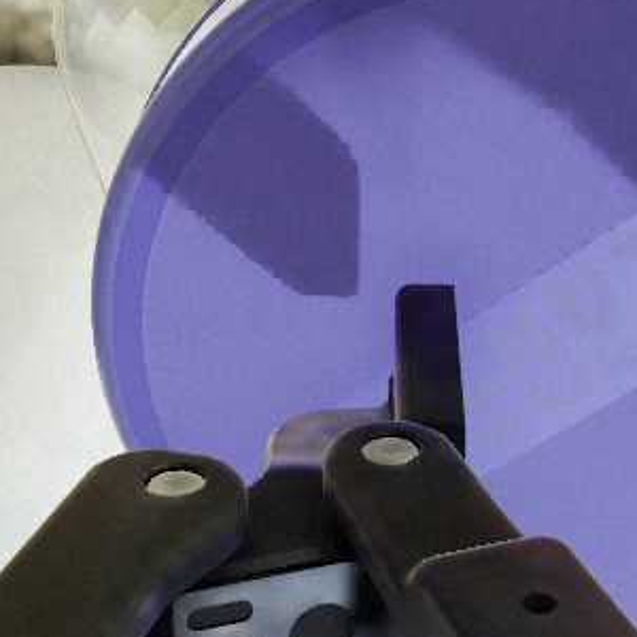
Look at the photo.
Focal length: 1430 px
In terms of depth, which comes first from the camera: point (584, 578) or point (217, 207)?
point (584, 578)
What's farther from the viewpoint: point (15, 629) or point (576, 196)?
point (576, 196)
Going by depth from the camera, is point (270, 257) the nearer one relative to point (5, 143)? (yes/no)
yes
Say how far point (217, 207) is from point (576, 196).
roughly 4.4 cm
